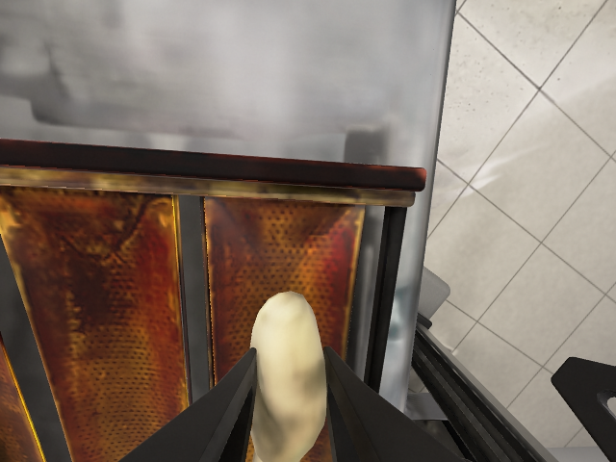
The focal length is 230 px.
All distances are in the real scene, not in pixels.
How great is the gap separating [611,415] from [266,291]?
151mm

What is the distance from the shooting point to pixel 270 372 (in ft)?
0.282

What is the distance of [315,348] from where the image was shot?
91 mm

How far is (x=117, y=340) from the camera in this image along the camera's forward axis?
0.150 metres

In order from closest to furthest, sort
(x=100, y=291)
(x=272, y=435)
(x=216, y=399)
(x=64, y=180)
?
(x=216, y=399) → (x=272, y=435) → (x=64, y=180) → (x=100, y=291)

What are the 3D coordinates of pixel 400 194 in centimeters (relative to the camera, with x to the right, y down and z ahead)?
(5.1, -2.0, 12.6)

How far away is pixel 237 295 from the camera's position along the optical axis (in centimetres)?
14.3

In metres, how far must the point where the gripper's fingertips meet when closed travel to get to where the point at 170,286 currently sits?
0.084

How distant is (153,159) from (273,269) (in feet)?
0.277

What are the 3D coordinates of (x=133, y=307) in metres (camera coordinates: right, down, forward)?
(-0.110, 0.048, 0.144)

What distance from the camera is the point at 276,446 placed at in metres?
0.087

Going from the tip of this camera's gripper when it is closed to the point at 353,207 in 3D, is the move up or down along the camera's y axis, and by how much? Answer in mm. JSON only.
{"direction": "up", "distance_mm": 72}

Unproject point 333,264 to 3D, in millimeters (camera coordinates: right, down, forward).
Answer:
(16, 21, 142)

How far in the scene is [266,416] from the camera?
0.090m

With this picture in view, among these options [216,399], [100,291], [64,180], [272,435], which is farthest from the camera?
[100,291]

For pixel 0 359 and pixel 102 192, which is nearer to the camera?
pixel 102 192

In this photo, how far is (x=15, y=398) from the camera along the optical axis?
152 millimetres

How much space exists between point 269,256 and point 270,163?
5.9cm

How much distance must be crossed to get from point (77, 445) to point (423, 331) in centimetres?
80.3

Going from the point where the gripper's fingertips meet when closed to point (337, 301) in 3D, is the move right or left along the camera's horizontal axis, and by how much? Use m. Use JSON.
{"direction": "right", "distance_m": 0.027}

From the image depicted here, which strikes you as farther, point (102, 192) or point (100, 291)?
point (100, 291)

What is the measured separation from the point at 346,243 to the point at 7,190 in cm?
18.1

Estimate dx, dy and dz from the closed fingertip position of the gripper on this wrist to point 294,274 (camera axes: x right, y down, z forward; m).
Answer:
(-0.001, -0.031, 0.040)

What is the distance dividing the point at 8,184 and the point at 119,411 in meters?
0.163

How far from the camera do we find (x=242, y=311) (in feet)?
0.483

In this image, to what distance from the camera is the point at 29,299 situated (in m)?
0.134
